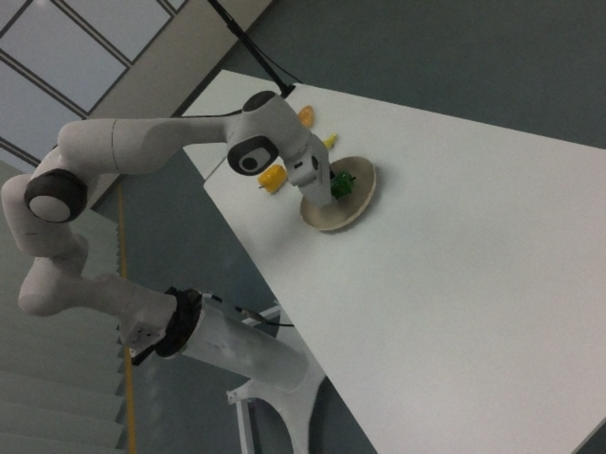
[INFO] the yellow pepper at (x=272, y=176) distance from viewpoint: 42.4 inches
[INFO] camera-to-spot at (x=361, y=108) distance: 41.9 inches
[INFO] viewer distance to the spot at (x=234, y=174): 54.0 inches
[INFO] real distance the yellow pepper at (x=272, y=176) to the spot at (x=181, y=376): 66.9 inches
